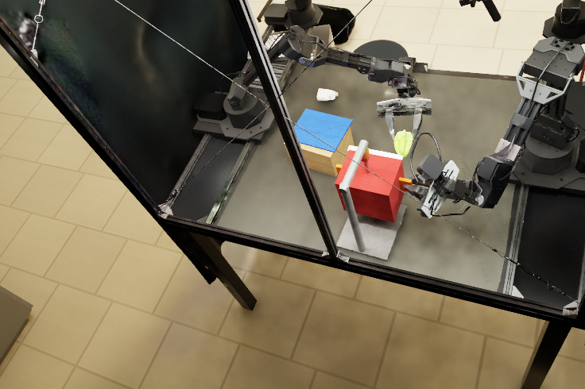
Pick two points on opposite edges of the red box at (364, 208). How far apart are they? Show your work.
Real span: about 29.0 cm
Edge pixels: (352, 251), (381, 151)
Apparent span = sqrt((381 - 352)^2 + (251 - 151)^2) = 104 px
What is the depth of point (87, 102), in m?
1.316
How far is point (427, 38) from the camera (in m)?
2.950
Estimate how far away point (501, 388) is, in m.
1.834
